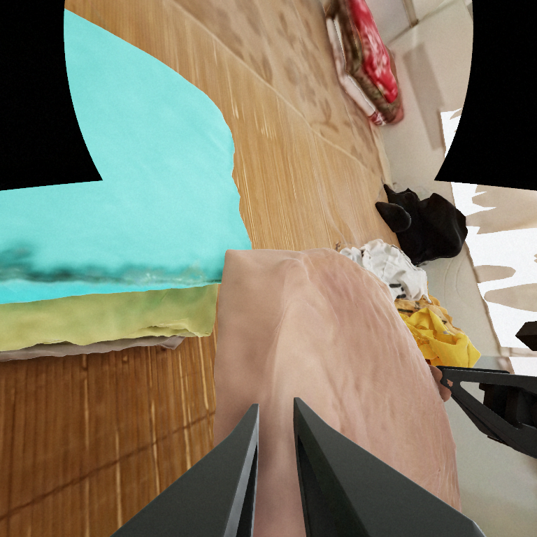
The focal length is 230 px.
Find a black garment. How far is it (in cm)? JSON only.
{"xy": [438, 238], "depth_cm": 102.2}
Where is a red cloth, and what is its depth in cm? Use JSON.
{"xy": [375, 54], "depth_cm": 101.4}
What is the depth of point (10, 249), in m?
0.107
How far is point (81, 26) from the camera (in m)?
0.202
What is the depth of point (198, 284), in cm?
15.5
